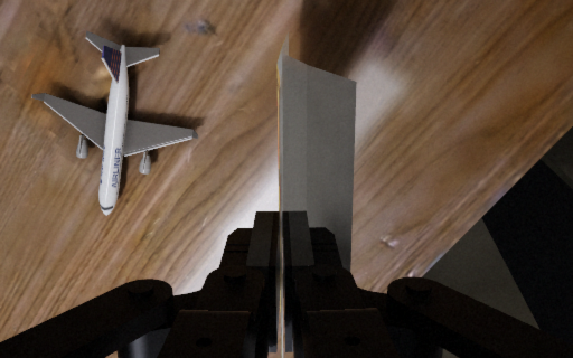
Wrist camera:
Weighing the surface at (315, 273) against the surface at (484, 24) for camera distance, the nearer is the surface at (315, 273).
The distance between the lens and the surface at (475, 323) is 9.8 centimeters.
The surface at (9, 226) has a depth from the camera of 50.0 centimeters.
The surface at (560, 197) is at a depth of 80.5 centimeters.
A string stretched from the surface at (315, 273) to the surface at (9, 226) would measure 46.5 centimeters.
